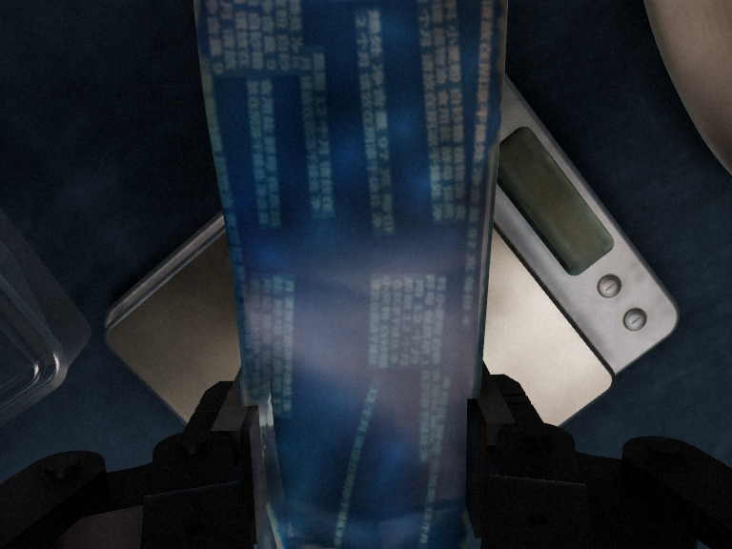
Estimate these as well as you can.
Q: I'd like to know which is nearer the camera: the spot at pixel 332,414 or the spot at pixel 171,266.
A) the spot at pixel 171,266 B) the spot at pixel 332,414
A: B
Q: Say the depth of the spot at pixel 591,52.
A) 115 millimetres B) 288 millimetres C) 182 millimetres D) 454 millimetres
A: C
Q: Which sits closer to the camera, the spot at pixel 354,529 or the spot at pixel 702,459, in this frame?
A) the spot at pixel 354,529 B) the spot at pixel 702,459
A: B
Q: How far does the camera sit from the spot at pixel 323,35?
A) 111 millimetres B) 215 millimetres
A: A
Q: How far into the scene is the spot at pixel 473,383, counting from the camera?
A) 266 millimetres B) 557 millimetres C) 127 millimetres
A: C
